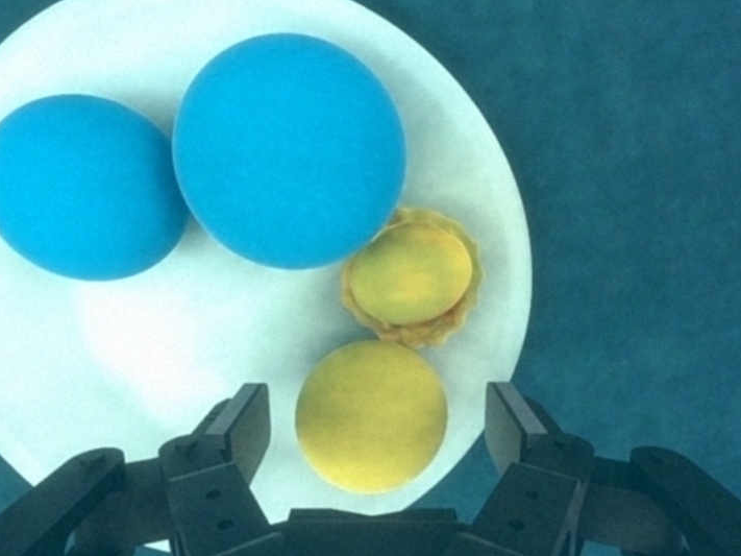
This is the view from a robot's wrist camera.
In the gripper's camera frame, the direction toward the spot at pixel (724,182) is up.
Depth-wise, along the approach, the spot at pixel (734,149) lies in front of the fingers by 46 mm.
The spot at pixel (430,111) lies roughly 97 mm from the fingertips.
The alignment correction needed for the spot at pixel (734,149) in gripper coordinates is 136 mm to the right and 86 mm up.
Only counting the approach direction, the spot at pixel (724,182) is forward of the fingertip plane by 46 mm.
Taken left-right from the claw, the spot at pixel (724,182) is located 134 mm to the right.
